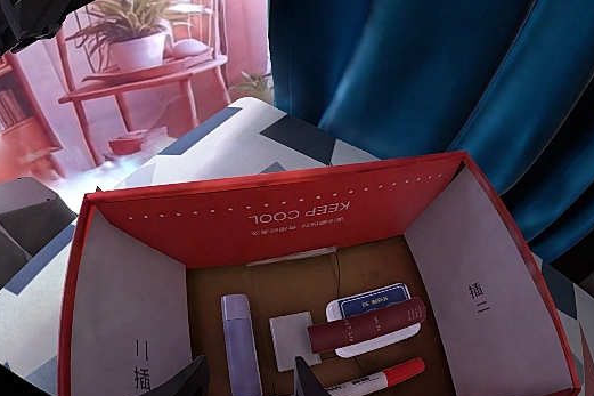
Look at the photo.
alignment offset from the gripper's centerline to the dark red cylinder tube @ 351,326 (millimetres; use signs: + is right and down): +66, +33
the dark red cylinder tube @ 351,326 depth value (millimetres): 174
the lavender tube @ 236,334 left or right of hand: left
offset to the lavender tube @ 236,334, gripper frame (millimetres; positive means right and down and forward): -18, +40, +70
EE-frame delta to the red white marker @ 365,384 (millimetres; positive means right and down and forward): +81, +86, +54
